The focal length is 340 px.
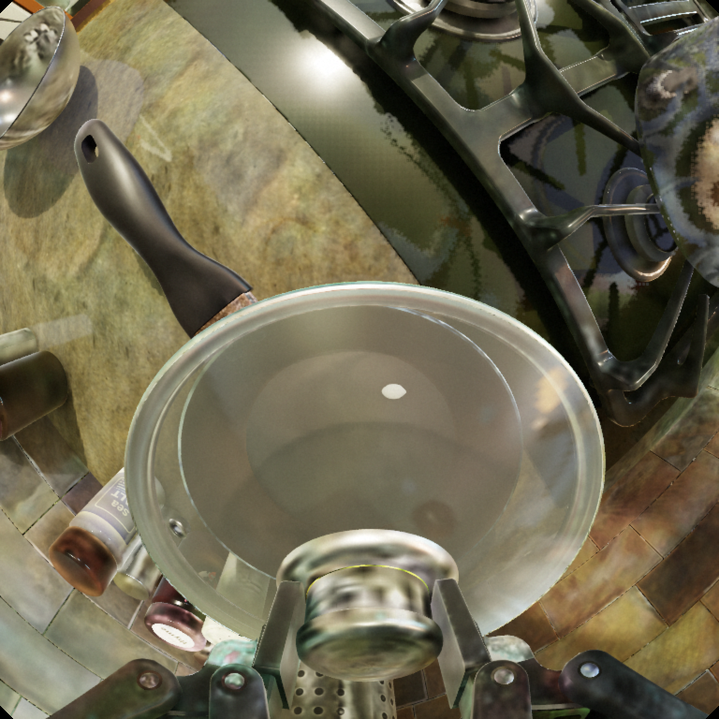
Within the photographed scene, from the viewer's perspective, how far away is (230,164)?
173 mm

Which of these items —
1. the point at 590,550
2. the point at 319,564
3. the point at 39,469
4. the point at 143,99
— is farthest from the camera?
the point at 590,550

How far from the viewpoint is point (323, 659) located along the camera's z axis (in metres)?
0.068

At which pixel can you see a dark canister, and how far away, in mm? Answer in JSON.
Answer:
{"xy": [39, 377], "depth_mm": 171}

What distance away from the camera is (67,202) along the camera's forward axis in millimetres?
169

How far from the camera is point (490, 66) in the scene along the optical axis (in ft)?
0.511

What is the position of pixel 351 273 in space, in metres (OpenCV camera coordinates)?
(-0.005, -0.049, 0.193)

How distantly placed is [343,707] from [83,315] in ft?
1.039

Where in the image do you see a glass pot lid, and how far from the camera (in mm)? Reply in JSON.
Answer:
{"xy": [389, 482], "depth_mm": 86}

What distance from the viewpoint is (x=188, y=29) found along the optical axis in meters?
0.141

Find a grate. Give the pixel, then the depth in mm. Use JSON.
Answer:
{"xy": [402, 64], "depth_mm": 133}

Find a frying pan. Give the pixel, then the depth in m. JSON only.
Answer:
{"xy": [193, 294], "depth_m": 0.151}

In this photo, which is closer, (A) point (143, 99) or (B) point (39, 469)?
(A) point (143, 99)

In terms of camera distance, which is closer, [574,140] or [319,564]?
[319,564]

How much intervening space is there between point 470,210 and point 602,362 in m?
0.124

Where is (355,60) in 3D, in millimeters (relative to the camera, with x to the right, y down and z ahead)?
(-3, -184, 156)

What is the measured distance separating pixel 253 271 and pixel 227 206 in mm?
43

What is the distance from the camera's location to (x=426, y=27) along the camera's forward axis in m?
0.115

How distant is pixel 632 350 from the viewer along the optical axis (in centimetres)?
20.6

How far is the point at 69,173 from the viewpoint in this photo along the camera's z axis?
6.41 inches

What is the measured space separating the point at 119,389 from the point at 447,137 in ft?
0.877
